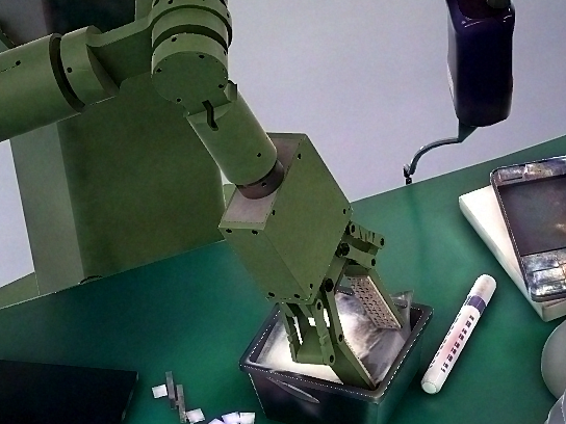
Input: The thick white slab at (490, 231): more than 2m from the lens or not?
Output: Yes.
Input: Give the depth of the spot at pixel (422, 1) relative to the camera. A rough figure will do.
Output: I'd estimate 4.4m.
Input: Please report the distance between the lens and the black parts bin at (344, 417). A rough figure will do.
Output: About 2.8m from the camera.
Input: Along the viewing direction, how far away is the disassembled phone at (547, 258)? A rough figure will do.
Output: 2.9m.
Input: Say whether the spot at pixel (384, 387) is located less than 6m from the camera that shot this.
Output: Yes.
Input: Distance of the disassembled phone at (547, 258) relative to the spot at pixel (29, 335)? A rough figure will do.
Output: It's about 0.4m.
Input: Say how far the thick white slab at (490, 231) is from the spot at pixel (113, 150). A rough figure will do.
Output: Somewhere around 0.3m.
